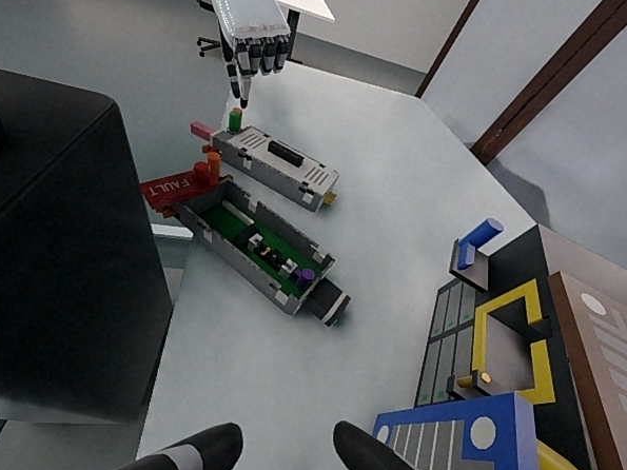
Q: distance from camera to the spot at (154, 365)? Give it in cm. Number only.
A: 78.1
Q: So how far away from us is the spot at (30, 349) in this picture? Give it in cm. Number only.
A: 25.4
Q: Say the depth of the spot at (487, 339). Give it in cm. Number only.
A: 19.8
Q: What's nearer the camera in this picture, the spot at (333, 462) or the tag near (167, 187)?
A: spot at (333, 462)
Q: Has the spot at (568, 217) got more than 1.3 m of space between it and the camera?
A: no
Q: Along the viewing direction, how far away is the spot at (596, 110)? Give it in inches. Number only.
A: 21.2
